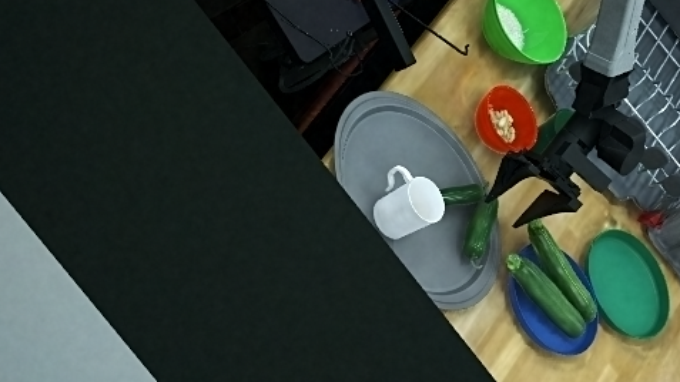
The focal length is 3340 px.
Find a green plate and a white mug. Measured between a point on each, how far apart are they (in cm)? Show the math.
Green plate: pixel (617, 297), depth ≈ 530.2 cm
White mug: pixel (425, 198), depth ≈ 498.7 cm
Gap in the image plane ≈ 34.8 cm
Depth gap = 530.2 − 498.7 = 31.5 cm
Distance = √(gap in the image plane² + depth gap²) = √(34.8² + 31.5²) = 46.9 cm
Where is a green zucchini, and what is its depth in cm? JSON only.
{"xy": [546, 297], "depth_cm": 511.3}
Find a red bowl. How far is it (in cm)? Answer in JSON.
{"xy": [503, 94], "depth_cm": 524.2}
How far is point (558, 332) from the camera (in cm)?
516.7
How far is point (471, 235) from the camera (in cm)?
507.2
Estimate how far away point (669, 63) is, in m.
5.581
